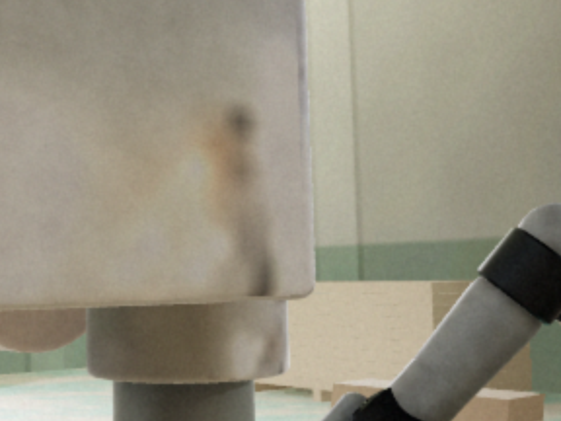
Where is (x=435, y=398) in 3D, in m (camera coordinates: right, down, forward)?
(0.150, 0.185, 1.013)

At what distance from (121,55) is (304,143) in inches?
2.64

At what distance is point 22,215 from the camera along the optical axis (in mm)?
233

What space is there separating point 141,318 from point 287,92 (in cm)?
7.9

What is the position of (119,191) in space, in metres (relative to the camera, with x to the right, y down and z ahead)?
(-0.041, -0.005, 0.252)

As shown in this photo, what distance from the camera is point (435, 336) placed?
1.044m

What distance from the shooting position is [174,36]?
267 millimetres

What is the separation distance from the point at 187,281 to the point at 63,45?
0.231ft

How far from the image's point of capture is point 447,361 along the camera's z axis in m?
1.020

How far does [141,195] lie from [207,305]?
0.039 m

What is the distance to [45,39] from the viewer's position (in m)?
0.240

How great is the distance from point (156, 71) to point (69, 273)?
0.060 metres

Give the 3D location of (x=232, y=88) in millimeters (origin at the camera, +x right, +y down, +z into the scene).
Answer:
(-13, -34, 280)

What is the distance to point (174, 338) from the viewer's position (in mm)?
274

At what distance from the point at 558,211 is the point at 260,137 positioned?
0.792 metres

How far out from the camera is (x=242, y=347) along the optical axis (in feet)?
0.919

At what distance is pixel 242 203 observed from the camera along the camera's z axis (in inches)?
10.99

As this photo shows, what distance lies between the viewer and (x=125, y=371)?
0.277 meters
